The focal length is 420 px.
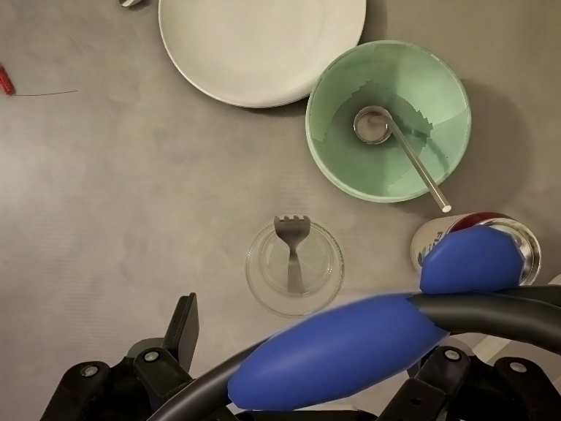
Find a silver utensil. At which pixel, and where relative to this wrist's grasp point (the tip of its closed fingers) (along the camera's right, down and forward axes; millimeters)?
(372, 119), offset (81, -128, 203)

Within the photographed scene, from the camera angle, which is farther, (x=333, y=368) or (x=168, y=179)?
(x=168, y=179)

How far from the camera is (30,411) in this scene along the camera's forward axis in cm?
41.6

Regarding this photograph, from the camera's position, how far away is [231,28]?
42.9 centimetres

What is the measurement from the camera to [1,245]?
0.429 meters

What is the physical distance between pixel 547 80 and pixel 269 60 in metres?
0.278

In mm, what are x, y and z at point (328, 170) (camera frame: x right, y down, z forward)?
(40, -33, 346)

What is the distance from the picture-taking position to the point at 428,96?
389mm

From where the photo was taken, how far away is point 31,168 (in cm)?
43.3

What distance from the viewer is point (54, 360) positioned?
0.418 meters

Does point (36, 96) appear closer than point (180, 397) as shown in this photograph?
No

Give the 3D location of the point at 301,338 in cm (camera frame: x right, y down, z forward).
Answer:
(0.3, 2.0, 6.5)

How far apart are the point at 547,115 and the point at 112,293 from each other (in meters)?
0.468

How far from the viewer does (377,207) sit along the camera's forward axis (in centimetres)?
41.3

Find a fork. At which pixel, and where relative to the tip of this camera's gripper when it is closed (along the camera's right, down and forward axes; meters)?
(291, 229), offset (0.000, -0.028, 0.083)

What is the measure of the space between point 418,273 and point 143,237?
0.902 ft

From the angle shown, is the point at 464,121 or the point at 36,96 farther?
the point at 36,96

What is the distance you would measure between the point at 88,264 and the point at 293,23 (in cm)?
32.3

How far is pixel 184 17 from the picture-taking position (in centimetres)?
43.0
